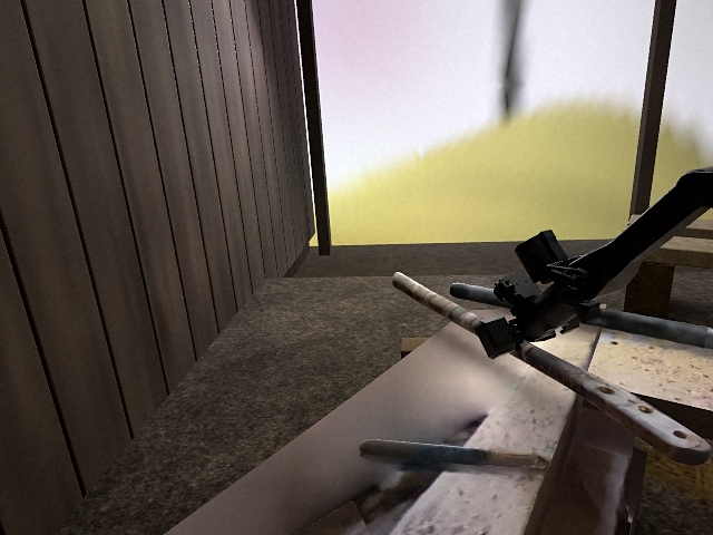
Query: What is the depth value of the long dark tool handle seen at 704,333?
Result: Approximately 89.0 cm
Query: Determine whether the spot at pixel 35,343 is positioned at a distance of less than 250 cm from the camera. Reply YES or NO.
Result: YES
Query: Camera-to-spot at pixel 612,404 range?
Result: Approximately 67.9 cm
